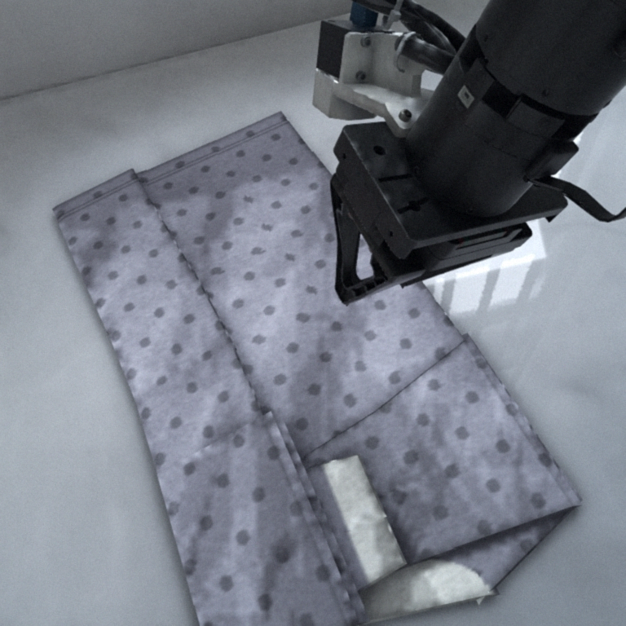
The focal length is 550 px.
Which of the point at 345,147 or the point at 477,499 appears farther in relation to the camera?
the point at 477,499

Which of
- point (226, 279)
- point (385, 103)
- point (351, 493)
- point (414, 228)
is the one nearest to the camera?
point (414, 228)

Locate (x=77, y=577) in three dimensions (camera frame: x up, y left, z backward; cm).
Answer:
(-16.4, 14.5, -34.0)

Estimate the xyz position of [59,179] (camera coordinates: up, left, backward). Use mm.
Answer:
(124, 237, -512)

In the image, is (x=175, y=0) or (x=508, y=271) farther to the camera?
(x=175, y=0)

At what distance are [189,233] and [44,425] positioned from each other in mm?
183

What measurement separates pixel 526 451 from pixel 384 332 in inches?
4.74

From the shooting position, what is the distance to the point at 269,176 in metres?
0.48

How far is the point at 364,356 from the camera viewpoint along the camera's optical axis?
385 millimetres

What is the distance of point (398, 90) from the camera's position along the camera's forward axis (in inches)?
10.57

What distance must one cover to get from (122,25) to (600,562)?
1.994 ft

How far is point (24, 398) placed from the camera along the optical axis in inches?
15.92

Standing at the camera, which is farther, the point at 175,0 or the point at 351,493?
the point at 175,0

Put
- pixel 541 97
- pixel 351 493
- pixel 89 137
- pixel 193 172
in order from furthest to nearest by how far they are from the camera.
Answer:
1. pixel 89 137
2. pixel 193 172
3. pixel 351 493
4. pixel 541 97

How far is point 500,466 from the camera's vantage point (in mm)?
335

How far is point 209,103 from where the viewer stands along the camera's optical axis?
0.54m

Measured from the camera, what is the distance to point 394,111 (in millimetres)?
245

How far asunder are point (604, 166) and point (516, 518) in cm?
29.7

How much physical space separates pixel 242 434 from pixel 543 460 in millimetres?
185

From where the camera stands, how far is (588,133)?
467 mm

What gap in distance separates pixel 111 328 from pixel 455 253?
279 millimetres

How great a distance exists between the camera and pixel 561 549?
1.042ft

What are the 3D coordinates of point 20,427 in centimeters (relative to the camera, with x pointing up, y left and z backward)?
(-8.2, 20.9, -39.3)
